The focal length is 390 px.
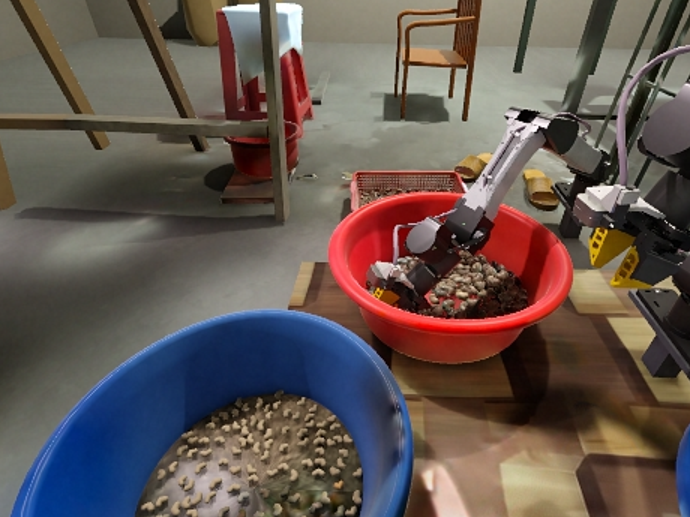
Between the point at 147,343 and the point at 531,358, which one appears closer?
the point at 531,358

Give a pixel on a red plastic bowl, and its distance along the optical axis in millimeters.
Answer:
[411,339], 664 millimeters

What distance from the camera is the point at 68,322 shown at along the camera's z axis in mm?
857

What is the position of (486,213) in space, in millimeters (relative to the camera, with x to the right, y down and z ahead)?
(264, -83, 699)

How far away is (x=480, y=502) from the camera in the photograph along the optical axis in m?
0.523

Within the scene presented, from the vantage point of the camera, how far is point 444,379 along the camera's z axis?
0.686m

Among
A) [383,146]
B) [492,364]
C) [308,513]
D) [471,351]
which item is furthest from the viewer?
[383,146]

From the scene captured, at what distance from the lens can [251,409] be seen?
64.4 centimetres

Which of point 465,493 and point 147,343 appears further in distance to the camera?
point 147,343

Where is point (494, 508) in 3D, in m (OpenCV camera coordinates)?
(0.205, 0.342, 0.516)

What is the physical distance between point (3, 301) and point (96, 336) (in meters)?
0.273

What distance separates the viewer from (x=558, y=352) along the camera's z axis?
71.8cm

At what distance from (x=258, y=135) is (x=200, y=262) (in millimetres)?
370

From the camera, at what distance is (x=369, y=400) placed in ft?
1.732

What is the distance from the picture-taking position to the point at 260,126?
1.062 metres

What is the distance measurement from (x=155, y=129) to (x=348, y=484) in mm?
1018

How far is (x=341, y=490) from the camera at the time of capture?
1.751ft

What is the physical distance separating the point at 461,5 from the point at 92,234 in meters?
1.899
